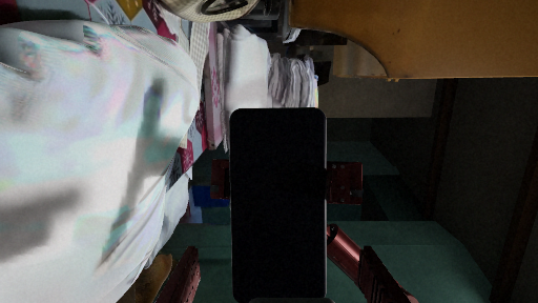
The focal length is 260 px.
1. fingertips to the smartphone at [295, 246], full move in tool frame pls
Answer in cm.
right by 1.4, down by 1.7, forward by 3.9
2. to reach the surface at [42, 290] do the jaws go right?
no
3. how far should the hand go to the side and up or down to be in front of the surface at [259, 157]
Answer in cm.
left by 1.3, up by 4.8
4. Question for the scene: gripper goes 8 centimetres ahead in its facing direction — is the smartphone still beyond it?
no
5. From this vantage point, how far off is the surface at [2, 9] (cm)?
20.6
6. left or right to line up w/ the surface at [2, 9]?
left
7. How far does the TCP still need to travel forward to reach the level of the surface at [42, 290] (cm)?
1.4
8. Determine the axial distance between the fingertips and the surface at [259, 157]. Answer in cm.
5.3
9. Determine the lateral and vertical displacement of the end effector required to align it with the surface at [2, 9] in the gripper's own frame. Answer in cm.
left by 21.8, up by 15.6
